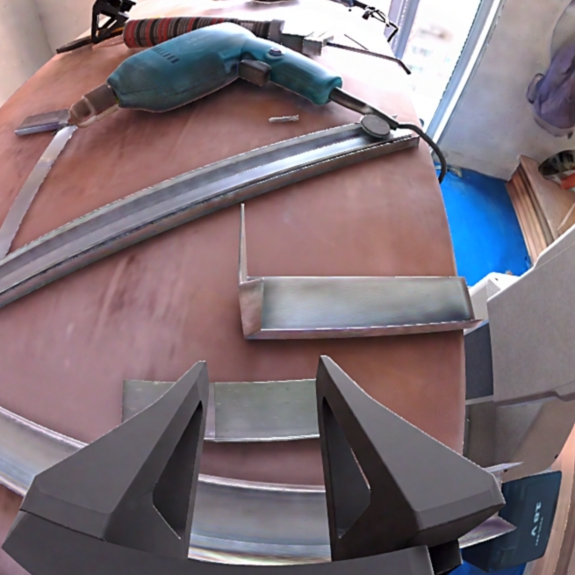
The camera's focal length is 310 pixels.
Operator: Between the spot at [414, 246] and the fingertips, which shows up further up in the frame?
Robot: The spot at [414, 246]
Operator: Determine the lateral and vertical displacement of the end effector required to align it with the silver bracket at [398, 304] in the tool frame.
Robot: 8.9 cm to the right; 2.1 cm down
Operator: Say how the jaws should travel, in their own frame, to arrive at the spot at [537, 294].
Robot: 33.5 cm to the right; 6.5 cm down; 15.2 cm forward
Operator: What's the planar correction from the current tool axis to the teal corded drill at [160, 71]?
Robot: 9.5 cm to the left; 14.1 cm up
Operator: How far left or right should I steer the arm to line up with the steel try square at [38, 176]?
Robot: 22.3 cm to the left
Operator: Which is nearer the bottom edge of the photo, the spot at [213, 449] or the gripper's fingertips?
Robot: The spot at [213, 449]
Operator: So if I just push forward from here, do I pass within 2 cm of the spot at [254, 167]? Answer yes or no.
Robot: No
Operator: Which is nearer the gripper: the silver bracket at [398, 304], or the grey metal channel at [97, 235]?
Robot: The silver bracket
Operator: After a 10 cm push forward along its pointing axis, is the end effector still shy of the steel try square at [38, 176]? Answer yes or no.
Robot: Yes
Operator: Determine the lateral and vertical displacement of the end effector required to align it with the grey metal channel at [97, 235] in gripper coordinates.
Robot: 12.2 cm to the left; 1.4 cm up
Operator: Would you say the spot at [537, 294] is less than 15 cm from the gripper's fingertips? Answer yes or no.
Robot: No
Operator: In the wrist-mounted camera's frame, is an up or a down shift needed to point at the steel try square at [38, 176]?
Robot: Up
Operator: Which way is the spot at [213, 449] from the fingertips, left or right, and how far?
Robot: 2.7 cm to the left
